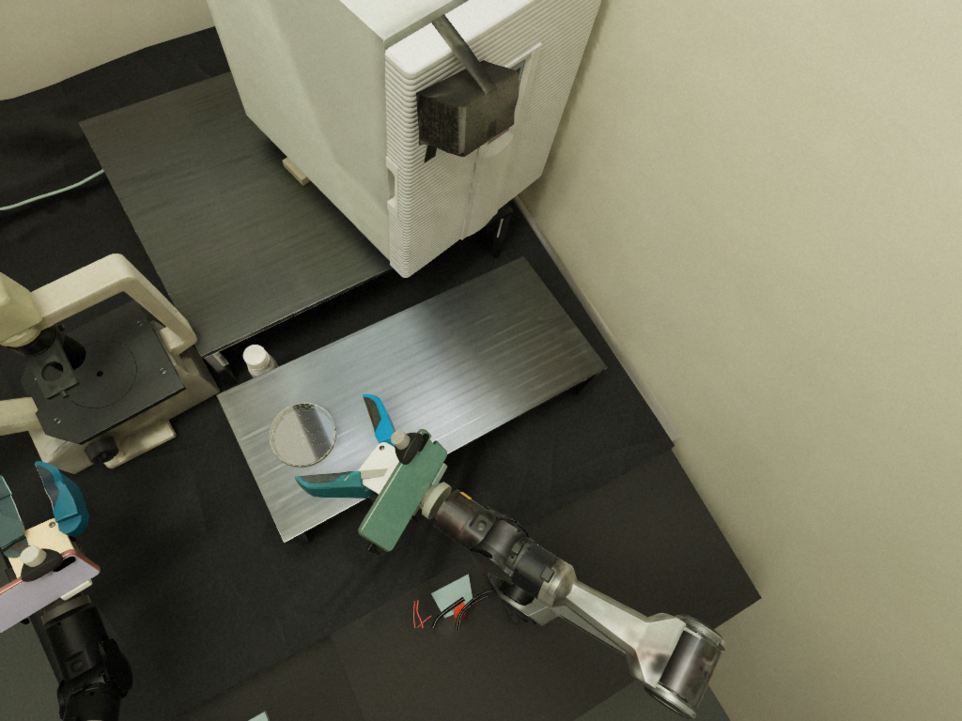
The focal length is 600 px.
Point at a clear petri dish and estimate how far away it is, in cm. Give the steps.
Position in the image: (307, 437)
Edge pixels: (269, 435), (337, 435)
Span in the image = 337 - 269 = 68 px
Physical span ≈ 10.2 cm
Distance from the camera = focal length · physical span / span in the image = 600 · 10.2 / 68 = 90.0 cm
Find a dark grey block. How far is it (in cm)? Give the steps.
Position in the image: (440, 108)
Edge pixels: (419, 135), (519, 85)
Span in the image = √((519 - 419)² + (135 - 85)²) = 112 px
Physical span ≈ 12.3 cm
Distance from the camera = focal length · physical span / span in the image = 600 · 12.3 / 112 = 65.9 cm
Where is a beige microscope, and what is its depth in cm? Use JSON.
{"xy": [123, 413], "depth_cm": 90.2}
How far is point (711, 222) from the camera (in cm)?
84.6
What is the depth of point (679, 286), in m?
0.979
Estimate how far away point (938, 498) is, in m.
0.723
